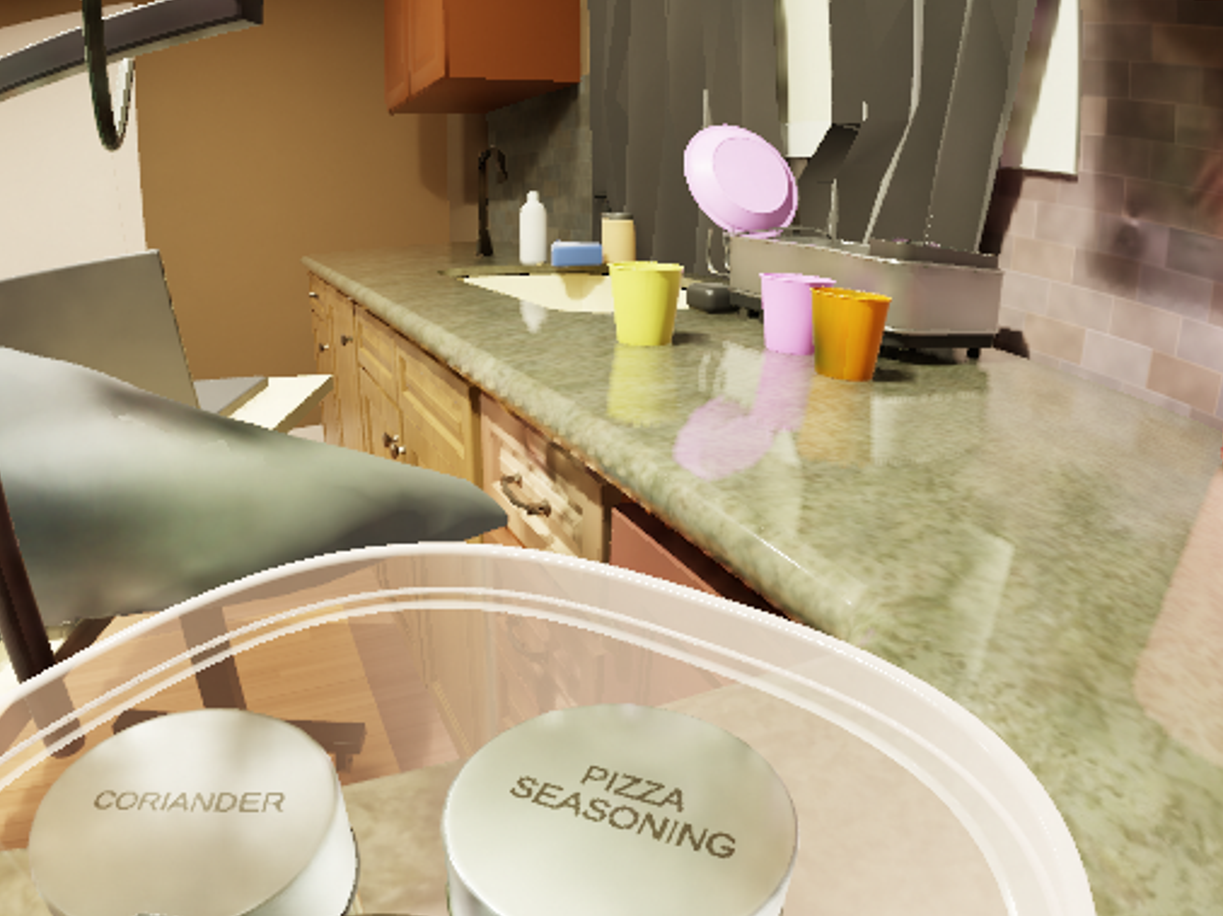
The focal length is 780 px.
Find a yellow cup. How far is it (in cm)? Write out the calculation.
Location: (651, 283)
Opposite edges: (614, 303), (678, 303)
Apparent span = 678 - 614 = 64 px
Real span ≈ 6.9 cm
Depth = focal length * real span / apparent span = 780 * 6.9 / 64 = 84.1 cm
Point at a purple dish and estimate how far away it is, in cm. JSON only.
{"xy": [719, 160], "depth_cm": 94.7}
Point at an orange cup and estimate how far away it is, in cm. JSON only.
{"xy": [849, 334], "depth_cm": 66.4}
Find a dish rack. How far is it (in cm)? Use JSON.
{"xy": [914, 291], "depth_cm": 73.6}
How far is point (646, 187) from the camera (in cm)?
159.7
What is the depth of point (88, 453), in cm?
51.5
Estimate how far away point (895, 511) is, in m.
0.41
